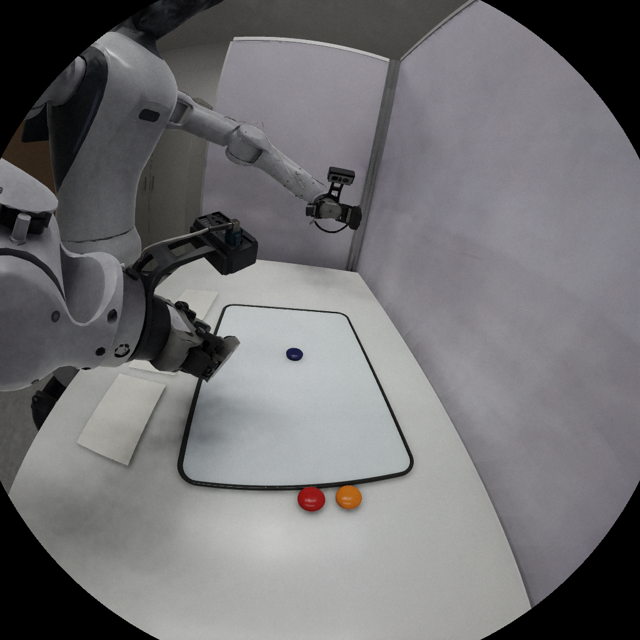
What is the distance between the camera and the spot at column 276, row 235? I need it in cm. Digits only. 91.0
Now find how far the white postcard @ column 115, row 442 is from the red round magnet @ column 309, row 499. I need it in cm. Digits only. 24.7
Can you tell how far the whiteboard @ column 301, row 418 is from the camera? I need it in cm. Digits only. 31.8
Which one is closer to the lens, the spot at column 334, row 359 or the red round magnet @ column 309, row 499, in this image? red round magnet @ column 309, row 499
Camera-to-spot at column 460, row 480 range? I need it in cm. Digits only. 25.1
